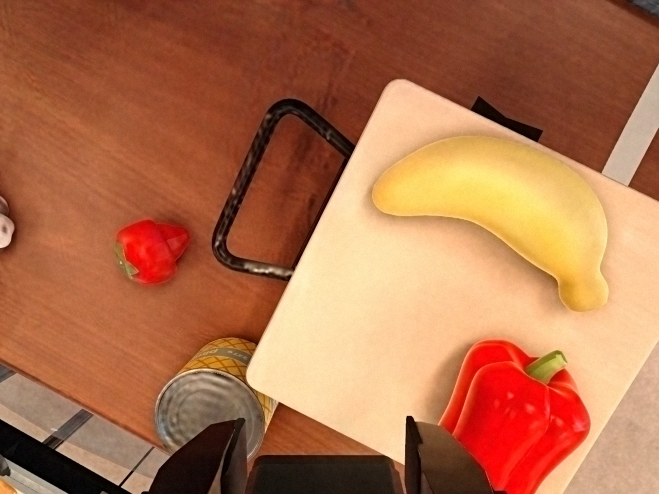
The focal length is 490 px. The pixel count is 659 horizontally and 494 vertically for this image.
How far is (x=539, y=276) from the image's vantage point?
7.87 inches

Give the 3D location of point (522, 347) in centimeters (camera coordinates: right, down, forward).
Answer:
(8.2, 4.2, 20.6)

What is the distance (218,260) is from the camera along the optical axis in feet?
0.892

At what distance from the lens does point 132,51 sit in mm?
301

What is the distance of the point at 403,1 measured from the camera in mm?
281

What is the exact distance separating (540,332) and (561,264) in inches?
1.68

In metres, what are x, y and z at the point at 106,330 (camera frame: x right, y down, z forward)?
(-0.154, 0.057, 0.335)

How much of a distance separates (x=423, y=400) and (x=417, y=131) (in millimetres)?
116

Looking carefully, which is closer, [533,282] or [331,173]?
[533,282]

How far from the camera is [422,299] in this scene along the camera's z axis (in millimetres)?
206

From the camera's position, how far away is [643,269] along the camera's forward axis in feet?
0.642

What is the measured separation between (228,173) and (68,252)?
12.4cm

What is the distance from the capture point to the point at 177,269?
0.322 m

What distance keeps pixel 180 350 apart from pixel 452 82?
0.809ft

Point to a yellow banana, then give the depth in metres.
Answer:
(508, 208), 0.168 metres

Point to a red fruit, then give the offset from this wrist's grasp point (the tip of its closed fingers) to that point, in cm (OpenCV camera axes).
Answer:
[158, 251], offset (-9.9, -6.2, 12.4)

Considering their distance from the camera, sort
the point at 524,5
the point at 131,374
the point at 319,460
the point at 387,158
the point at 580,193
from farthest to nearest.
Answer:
the point at 131,374, the point at 524,5, the point at 387,158, the point at 580,193, the point at 319,460

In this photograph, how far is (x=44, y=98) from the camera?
1.020 ft

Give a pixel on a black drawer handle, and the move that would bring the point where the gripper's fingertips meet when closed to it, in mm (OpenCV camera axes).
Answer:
(253, 158), offset (-40, -112, 99)

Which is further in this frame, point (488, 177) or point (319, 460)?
point (488, 177)
